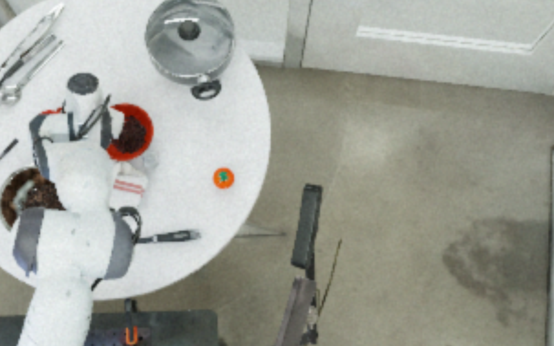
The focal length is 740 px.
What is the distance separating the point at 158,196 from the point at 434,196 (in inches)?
46.28

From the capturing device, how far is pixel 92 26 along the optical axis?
81.98 inches

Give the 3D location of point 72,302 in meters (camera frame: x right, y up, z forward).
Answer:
(-0.338, -0.215, 1.195)

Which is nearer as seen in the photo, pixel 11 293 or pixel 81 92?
pixel 81 92

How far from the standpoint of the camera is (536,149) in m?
2.797

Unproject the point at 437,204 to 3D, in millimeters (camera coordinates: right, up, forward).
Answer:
(576, -111, 2733)

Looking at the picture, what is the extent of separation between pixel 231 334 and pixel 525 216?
112.7cm

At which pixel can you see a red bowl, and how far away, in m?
(147, 119), 1.973 m

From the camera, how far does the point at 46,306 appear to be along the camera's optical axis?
3.910ft

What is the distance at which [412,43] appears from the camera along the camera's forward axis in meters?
2.535

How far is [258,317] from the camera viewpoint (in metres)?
2.609

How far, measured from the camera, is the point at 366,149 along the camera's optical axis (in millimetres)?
2776

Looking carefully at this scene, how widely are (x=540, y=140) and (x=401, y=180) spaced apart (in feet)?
1.744

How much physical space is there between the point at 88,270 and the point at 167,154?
0.776m

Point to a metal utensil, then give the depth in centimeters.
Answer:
(8, 96), 201.7 centimeters

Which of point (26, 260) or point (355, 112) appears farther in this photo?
point (355, 112)

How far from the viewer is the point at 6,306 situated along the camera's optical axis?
8.479ft

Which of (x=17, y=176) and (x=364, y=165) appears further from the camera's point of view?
(x=364, y=165)

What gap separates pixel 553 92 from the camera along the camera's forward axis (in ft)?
9.249

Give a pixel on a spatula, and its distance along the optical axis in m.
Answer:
[41, 46], 2.037 m

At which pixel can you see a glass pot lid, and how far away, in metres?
[176, 46], 1.936 metres
